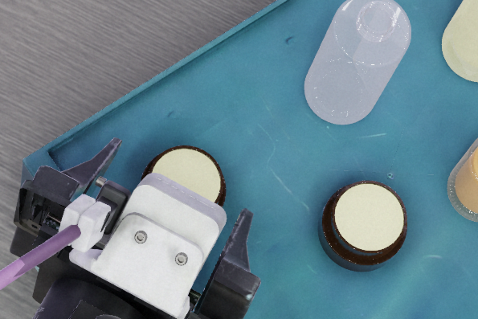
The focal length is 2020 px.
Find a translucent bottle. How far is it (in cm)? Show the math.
Position in the image: (356, 69)
Endpoints: (322, 41), (391, 76)
Span in the image = √((391 − 322)² + (76 − 41)²) = 77 px
Actual span ≈ 4.0 cm
Distance from the camera = focal length × actual span ÷ span in the image = 2020 × 4.0 ÷ 77 = 104.9 cm
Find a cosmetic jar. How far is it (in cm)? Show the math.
Position in the image: (357, 234)
Endpoints: (330, 258), (396, 192)
Span in the image = √((396 − 330)² + (258 − 192)²) = 93 px
Actual span ≈ 4.9 cm
Distance from the camera = focal length × actual span ÷ span in the image = 2020 × 4.9 ÷ 93 = 106.4 cm
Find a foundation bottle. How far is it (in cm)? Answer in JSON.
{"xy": [471, 181], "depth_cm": 105.2}
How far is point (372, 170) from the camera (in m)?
1.097
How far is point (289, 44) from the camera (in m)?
1.112
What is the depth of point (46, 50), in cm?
127.1
